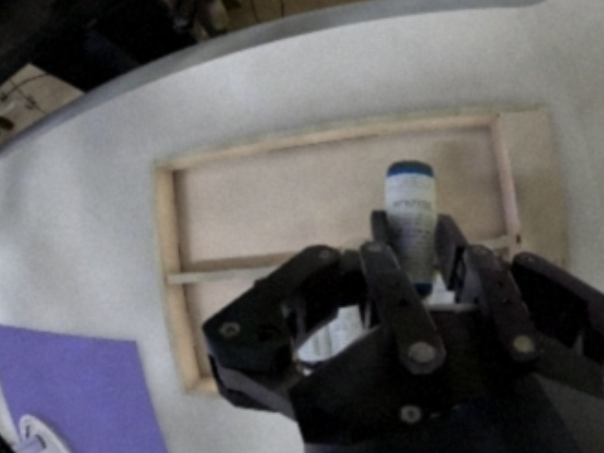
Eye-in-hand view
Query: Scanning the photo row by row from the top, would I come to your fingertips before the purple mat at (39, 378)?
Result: yes
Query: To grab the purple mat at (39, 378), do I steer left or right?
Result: left
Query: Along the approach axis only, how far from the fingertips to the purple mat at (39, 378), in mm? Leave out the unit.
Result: 6
